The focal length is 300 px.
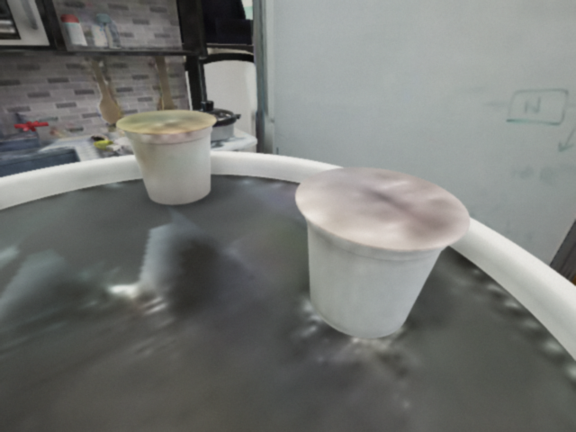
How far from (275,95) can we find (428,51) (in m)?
0.554

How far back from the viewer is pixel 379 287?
84mm

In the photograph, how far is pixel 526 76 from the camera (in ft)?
2.222

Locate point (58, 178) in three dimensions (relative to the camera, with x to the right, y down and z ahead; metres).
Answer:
(-0.136, -0.022, 0.178)

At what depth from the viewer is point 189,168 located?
162mm

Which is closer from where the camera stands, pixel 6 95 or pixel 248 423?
pixel 248 423

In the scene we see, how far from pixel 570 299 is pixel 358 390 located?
0.262 ft

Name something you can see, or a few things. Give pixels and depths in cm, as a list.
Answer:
- white cup [173,175]: 16.0 cm

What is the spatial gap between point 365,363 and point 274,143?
1205 millimetres

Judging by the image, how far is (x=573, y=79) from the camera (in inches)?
24.92

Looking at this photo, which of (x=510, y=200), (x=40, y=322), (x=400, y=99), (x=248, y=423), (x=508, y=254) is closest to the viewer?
(x=248, y=423)

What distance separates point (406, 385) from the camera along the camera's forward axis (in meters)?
0.086

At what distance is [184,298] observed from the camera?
0.111m

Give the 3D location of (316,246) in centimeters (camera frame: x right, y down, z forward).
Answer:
(0.9, 0.9, 9.1)

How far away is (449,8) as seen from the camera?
2.362ft

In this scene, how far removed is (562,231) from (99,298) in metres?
0.978

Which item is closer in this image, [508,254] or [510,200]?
[508,254]

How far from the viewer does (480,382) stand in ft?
0.288
